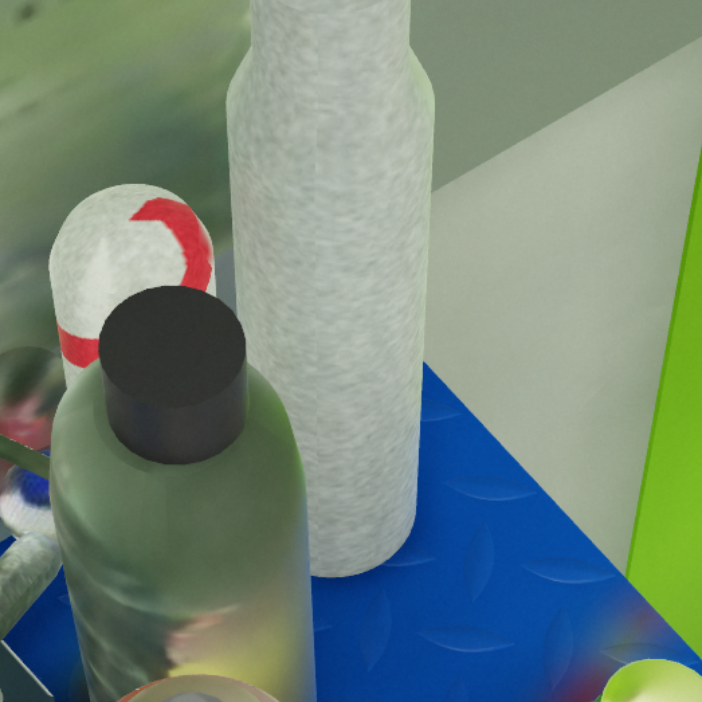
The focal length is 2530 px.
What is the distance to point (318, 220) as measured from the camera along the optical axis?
28.40 inches

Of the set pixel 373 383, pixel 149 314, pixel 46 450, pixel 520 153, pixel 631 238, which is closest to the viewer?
pixel 149 314

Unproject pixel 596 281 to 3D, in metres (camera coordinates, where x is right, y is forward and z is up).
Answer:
(0.113, 1.162, 0.032)

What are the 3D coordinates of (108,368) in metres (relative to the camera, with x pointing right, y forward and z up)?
(-0.062, 0.645, -0.004)

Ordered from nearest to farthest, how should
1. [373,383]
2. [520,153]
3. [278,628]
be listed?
[278,628], [373,383], [520,153]

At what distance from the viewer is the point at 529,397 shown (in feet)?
3.943

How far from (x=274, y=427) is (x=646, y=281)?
543 mm

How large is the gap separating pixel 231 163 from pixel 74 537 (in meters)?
0.124

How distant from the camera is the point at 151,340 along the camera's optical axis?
2.130 feet

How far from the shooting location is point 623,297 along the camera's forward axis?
1.191 meters

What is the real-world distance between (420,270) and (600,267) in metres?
0.397

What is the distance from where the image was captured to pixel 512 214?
1.069m

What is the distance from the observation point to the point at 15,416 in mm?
856

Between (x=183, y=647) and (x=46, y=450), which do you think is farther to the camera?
(x=46, y=450)

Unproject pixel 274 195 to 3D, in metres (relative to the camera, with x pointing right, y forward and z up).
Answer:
(-0.022, 0.719, 0.044)

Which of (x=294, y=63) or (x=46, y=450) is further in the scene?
(x=46, y=450)

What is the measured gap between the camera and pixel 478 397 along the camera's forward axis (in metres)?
1.168

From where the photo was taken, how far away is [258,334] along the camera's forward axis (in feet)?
2.569

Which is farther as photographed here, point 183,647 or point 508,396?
point 508,396

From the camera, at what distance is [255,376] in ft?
2.266

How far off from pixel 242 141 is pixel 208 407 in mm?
104

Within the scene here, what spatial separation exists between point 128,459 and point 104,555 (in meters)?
0.030

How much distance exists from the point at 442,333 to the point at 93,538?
0.448 metres
